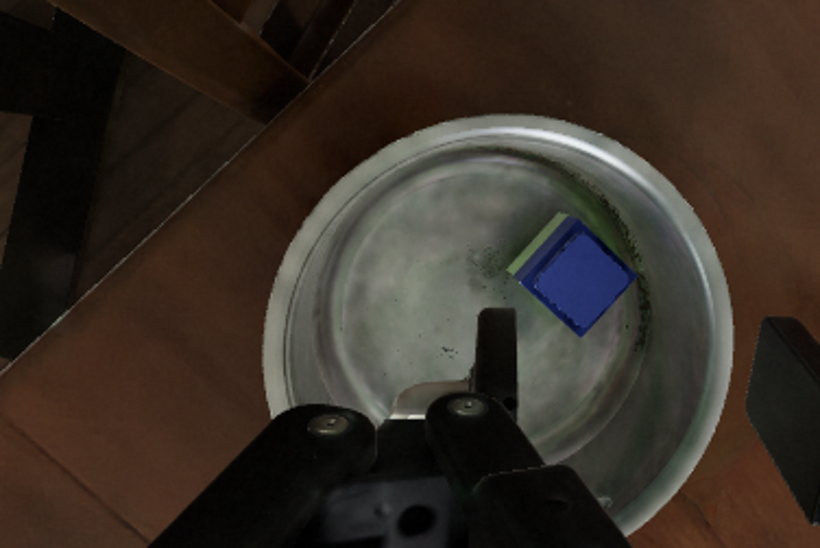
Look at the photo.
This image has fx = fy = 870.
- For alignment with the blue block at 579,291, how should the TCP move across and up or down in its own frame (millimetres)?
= 5 to the right, then 45 down
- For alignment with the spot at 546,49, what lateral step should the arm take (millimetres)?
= 4 to the left
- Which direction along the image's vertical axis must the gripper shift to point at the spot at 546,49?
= up
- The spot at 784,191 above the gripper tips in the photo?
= yes
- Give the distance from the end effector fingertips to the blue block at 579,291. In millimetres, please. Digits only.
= 147
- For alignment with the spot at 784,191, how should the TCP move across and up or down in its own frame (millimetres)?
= 98 to the right, then 26 down
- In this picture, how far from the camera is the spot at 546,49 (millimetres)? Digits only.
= 348
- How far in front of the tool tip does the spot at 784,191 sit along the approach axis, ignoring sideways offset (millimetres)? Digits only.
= 205
